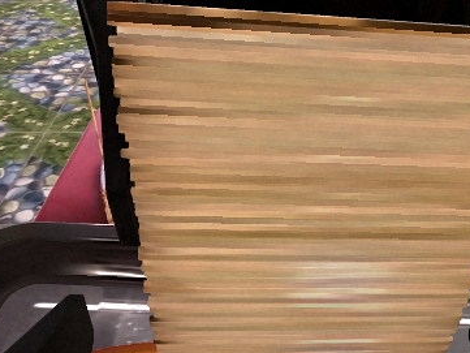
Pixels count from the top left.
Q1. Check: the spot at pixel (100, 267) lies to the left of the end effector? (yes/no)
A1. Yes.

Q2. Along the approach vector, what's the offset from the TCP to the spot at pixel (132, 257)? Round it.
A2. 11 centimeters.

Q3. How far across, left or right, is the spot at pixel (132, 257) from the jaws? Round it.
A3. 7 centimeters left.

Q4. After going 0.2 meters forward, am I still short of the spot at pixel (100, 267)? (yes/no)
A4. No.

